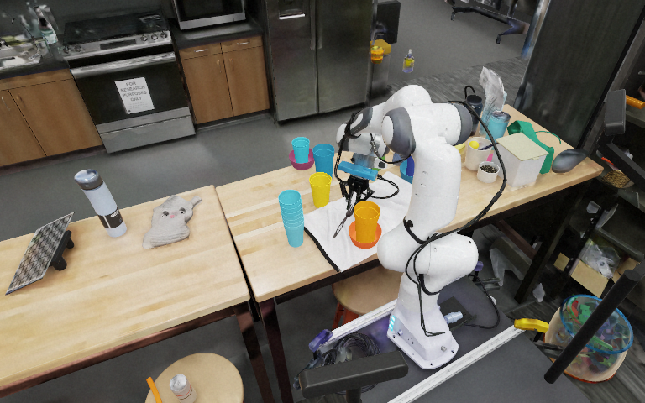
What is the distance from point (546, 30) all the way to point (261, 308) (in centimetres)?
189.1

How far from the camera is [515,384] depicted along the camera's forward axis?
117.0 cm

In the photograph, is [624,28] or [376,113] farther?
[624,28]

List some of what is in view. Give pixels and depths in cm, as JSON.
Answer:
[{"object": "light blue cup", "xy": [299, 144], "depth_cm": 181.2}, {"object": "grey plush toy", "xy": [176, 208], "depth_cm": 163.9}, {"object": "chequered panel", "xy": [41, 244], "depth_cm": 149.2}, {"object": "can", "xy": [180, 383], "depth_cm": 133.6}]

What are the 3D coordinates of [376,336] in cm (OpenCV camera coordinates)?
(16.9, 42.1, 129.1)

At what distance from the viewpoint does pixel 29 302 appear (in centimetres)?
135.8

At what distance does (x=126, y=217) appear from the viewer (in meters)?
1.637

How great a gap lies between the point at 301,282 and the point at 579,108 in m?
1.693

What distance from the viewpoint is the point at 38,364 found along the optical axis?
120.1cm

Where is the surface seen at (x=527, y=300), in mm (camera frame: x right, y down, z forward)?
(1238, 595, 2494)

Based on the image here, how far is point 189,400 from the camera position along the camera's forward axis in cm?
137.6

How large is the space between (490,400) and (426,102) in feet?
2.711

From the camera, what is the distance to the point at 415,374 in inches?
47.18

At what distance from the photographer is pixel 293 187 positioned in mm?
1737

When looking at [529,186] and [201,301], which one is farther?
[529,186]

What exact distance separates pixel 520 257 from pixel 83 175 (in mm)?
2439

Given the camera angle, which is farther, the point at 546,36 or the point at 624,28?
the point at 546,36

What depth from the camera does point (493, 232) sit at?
289.9cm
